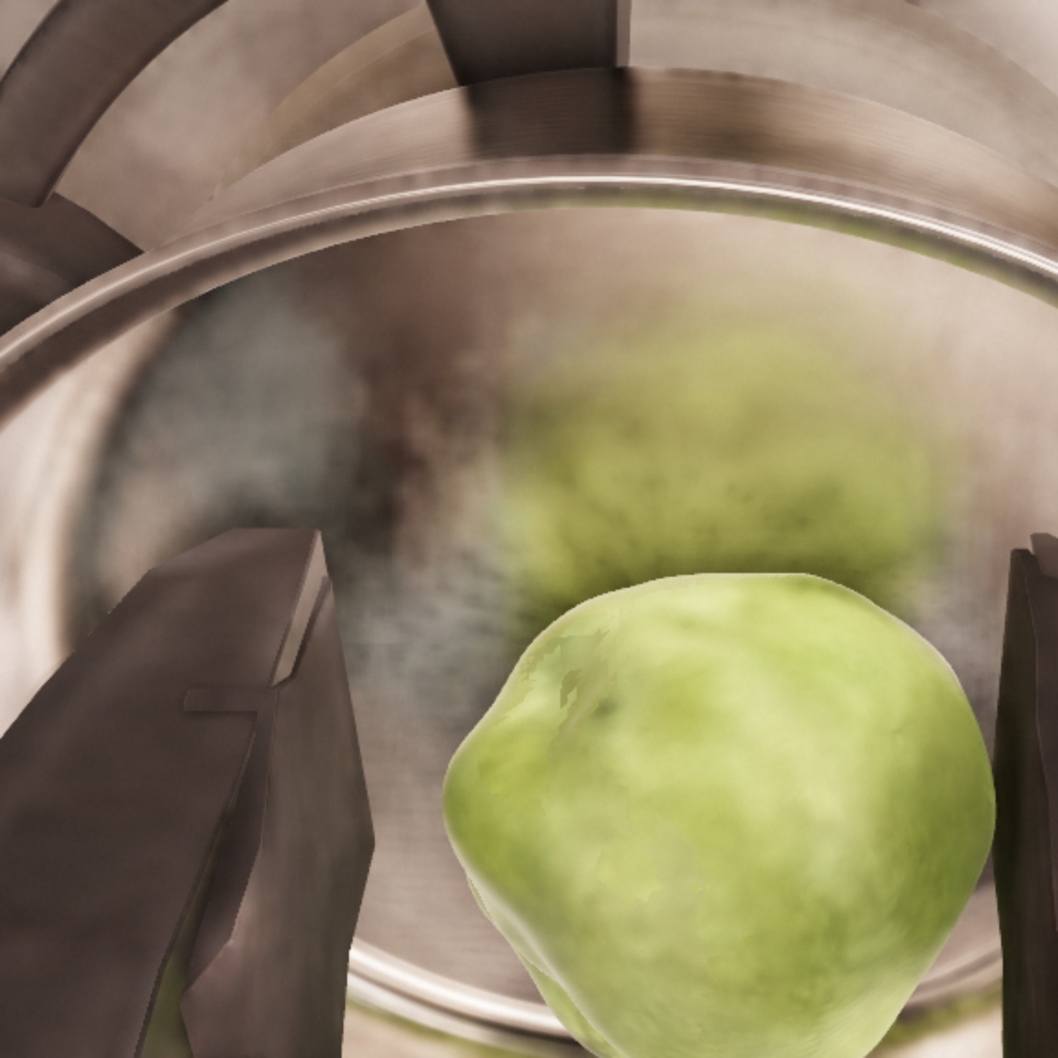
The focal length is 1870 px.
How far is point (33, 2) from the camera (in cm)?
12.7
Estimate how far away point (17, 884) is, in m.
0.088
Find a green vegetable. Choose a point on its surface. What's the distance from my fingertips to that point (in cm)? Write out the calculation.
Where the fingertips would meet: at (677, 682), depth ≈ 12.1 cm
Green vegetable: at (702, 731), depth ≈ 10.4 cm
Ahead = object depth − fingertip depth = 10.4 − 12.1 = -1.7 cm
Right of the fingertips ≈ 0.2 cm
Down from the fingertips ≈ 0.1 cm
Total distance = √(ahead² + right² + down²) = √((-1.7)² + 0.2² + 0.1²) = 1.7 cm
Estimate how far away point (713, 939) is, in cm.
10.2
